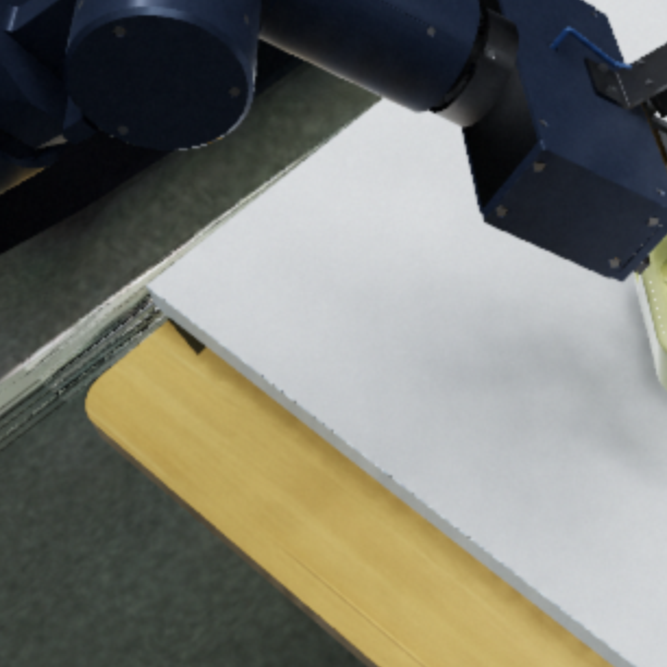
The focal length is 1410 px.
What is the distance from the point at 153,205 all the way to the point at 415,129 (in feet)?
3.46

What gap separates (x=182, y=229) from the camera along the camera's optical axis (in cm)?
185.2

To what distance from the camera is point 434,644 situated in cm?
67.2

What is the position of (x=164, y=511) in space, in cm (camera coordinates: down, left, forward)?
(19.3, 18.3, 156.5)

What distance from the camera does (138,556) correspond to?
5.033 ft

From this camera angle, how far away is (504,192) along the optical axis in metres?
0.56

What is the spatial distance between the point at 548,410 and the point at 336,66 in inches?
9.13

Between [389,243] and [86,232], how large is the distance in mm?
1132

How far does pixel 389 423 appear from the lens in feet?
2.42

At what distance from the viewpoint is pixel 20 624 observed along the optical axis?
1.52m

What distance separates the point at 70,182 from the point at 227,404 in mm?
1150

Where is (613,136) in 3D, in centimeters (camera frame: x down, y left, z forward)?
(-8.3, -11.8, 58.7)

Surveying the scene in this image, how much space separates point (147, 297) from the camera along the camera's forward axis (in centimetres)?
171.4

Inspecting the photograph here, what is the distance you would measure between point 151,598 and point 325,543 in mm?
812

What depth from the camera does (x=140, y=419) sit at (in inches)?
31.79

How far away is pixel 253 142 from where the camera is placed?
1.93 m

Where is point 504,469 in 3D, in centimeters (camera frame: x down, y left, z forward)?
(6.8, -8.5, 70.2)

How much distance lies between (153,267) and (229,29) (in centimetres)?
127.5
